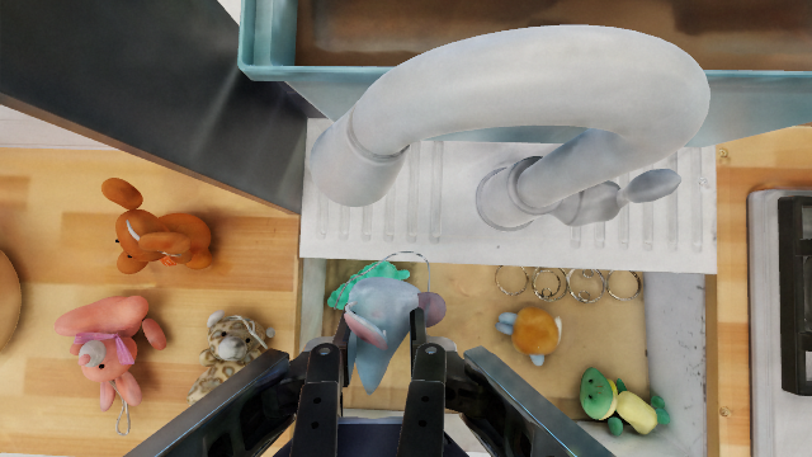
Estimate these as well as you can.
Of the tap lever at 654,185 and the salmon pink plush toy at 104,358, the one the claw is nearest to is the tap lever.
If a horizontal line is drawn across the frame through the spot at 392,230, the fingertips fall below it.
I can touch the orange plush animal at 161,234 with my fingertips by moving 14 centimeters left, 3 centimeters up and 5 centimeters forward.
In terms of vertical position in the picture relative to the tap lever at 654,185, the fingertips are further down.
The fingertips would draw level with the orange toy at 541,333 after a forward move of 13 centimeters.
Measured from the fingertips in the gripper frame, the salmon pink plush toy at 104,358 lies 20 centimeters left, 6 centimeters down and 5 centimeters forward.
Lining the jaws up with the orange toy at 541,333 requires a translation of 14 centimeters right and 9 centimeters down.
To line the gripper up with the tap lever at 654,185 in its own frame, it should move 13 centimeters right and 7 centimeters up.
